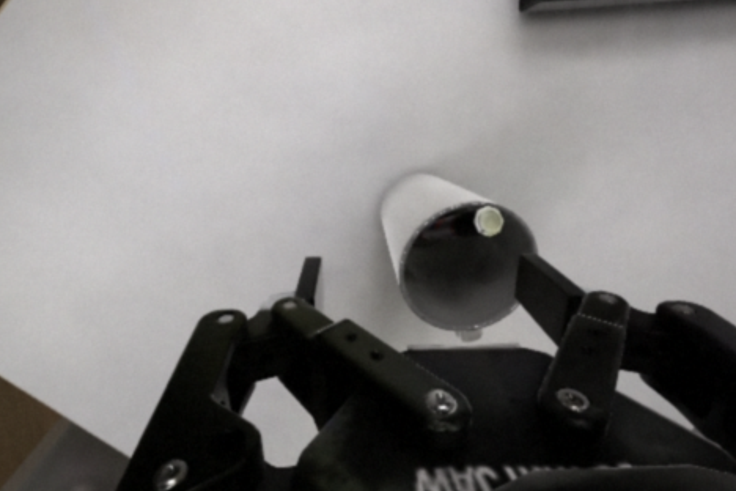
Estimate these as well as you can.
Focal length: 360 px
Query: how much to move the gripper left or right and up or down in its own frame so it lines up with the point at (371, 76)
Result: Left: 1.2cm, then up: 9.3cm
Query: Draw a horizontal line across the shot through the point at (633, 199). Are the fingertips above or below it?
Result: Below
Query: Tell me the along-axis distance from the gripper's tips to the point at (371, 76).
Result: 16.4cm
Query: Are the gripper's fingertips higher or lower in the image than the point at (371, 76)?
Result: Lower
